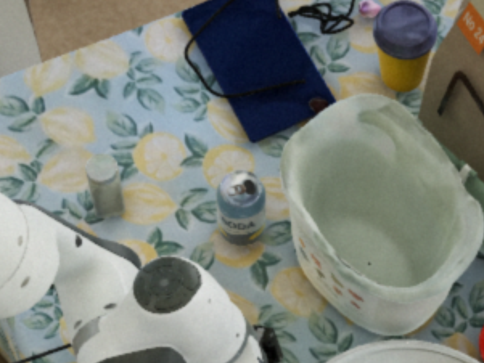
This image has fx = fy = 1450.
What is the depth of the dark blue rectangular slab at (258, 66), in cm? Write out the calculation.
Physical size ≈ 13.9 cm
Opposite edges: (220, 88), (302, 43)
Apparent size = √((302 - 220)² + (88 - 43)²) = 94 px
Depth = focal length · physical size / apparent size = 1450 · 13.9 / 94 = 214.4 cm
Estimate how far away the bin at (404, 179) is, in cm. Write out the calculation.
Physical size ≈ 19.4 cm
Opposite edges: (317, 248), (446, 155)
Apparent size = √((446 - 317)² + (248 - 155)²) = 159 px
Depth = focal length · physical size / apparent size = 1450 · 19.4 / 159 = 176.9 cm
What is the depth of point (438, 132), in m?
1.933
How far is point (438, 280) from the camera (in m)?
1.726
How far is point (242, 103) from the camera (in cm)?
207.4
